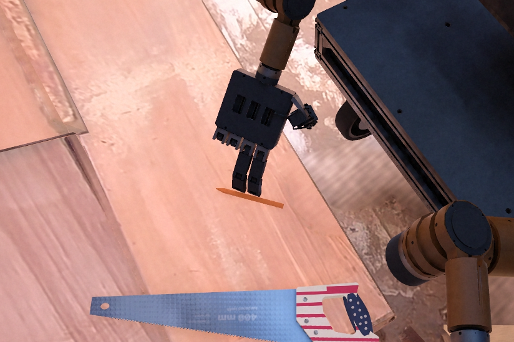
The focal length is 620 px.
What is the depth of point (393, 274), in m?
0.874
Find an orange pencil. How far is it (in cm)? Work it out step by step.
Position in the image: (224, 190)
Endpoints: (215, 188), (283, 206)
Size in the image = √((283 − 215)² + (206 − 188)²) = 70 px
Actual size ≈ 14.9 cm
Distance = focal length × actual size / size in the image = 620 × 14.9 / 70 = 132.0 cm
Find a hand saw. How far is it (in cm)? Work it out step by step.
Position in the image: (286, 319)
Endpoints: (89, 312), (368, 312)
Size in the image = 368 − 89 = 279 px
Actual size ≈ 53.8 cm
Distance = focal length × actual size / size in the image = 620 × 53.8 / 279 = 119.6 cm
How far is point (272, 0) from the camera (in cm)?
113.3
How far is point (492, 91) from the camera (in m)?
1.148
